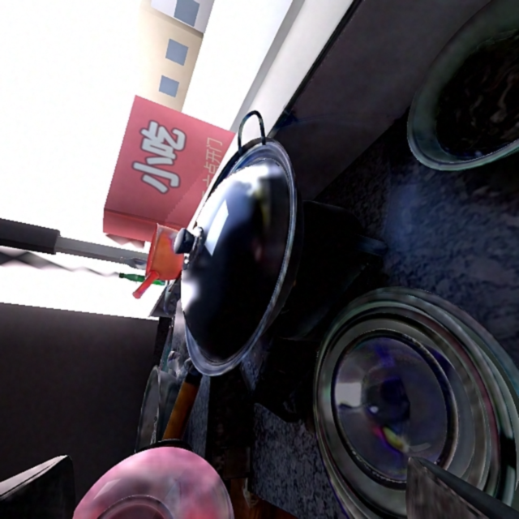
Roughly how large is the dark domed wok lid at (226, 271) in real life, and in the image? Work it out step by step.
Actual span ~ 36.7 cm
Opposite edges: (201, 373), (258, 143)
Span in pixels = sqrt((258 - 201)**2 + (373 - 143)**2) = 237 px
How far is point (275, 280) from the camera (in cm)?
35.0
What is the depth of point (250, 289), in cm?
35.9
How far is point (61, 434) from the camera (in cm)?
140.9
